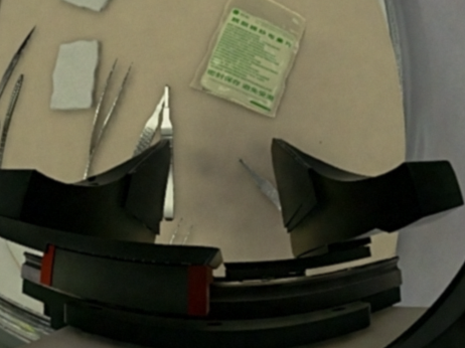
Report fingertip-to-long metal needle holder seen at column 16, row 95 range. Tell me briefly.
9.7 inches in a straight line.
How far do I shift left or right to line up with the beige surgical drape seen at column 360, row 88? Tell me briefly.
Best guess: 6.9 inches right.
Is the gripper pointing at the point at column 329, row 50 tightly enough, meaning within 2 inches? Write 1 for yes and 0 for no.
0
At what distance from the camera does the beige surgical drape appear? Tell me briefly.
Around 9.1 inches.
